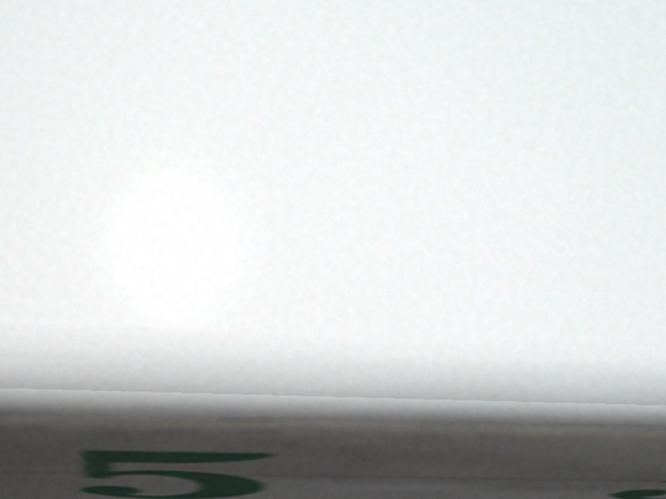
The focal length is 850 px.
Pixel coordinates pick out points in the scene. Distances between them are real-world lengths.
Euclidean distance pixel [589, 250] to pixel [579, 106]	1 cm.
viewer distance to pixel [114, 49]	6 cm.
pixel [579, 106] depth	6 cm.
